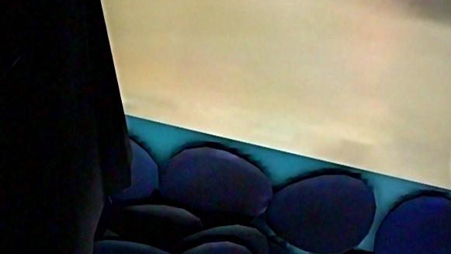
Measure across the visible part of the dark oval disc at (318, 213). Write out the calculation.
True size ≈ 2.0 cm
Endpoints: (265, 218), (375, 209)
Size in pixels = √((375 − 265)² + (218 − 209)²) = 110 px
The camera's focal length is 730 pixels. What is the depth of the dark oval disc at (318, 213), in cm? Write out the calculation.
Depth = focal length × true size / size in pixels = 730 × 2.0 / 110 = 13.3 cm
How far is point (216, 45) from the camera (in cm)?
11.1
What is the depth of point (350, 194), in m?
0.128
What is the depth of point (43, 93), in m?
0.046
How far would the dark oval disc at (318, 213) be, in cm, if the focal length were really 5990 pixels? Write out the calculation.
Depth = focal length × true size / size in pixels = 5990 × 2.0 / 110 = 108.9 cm
